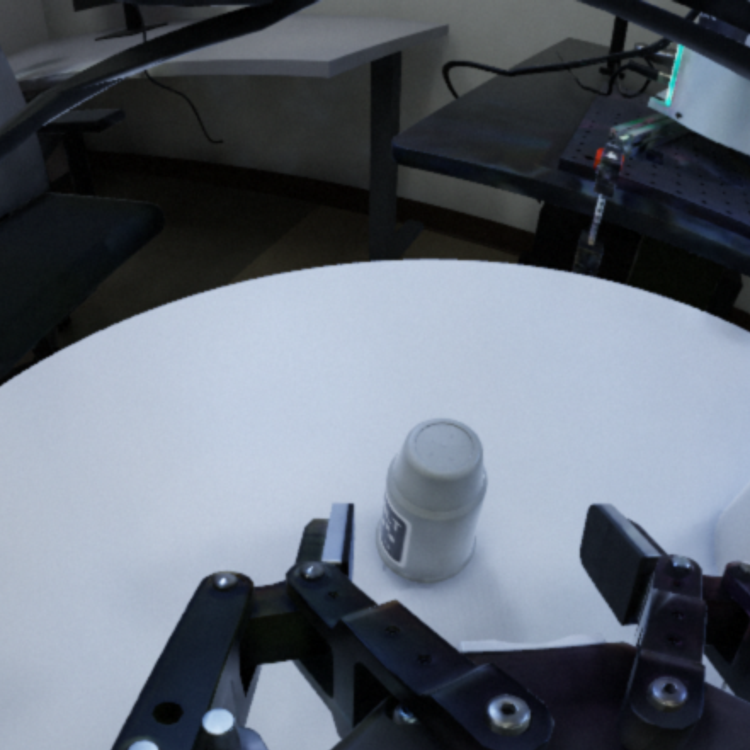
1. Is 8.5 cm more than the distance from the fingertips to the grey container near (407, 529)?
yes
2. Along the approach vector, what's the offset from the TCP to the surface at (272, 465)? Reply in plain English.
9.8 cm ahead.
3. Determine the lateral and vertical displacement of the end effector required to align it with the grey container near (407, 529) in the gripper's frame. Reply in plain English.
It's 1.7 cm to the left and 1.9 cm down in the gripper's frame.
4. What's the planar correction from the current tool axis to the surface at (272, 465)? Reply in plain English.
In the gripper's own frame, pointing the fingers straight at the surface at (272, 465) calls for a shift of 8.1 cm to the left and 1.9 cm down.
